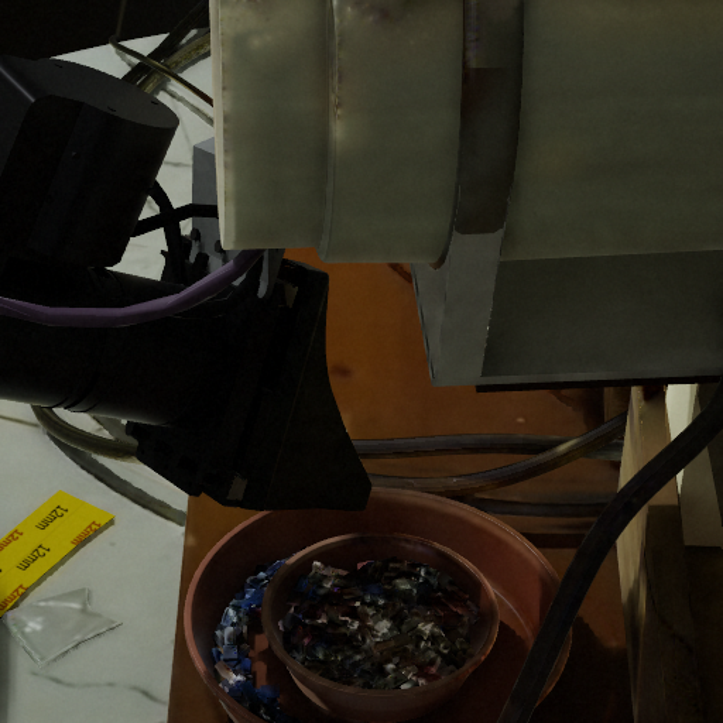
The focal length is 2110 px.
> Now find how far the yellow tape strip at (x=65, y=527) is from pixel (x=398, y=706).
Approximately 0.234 metres
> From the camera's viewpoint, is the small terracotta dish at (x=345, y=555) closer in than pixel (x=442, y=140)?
Nope
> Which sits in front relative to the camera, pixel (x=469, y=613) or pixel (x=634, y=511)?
Pixel (x=634, y=511)
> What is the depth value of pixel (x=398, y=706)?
Approximately 0.877 metres
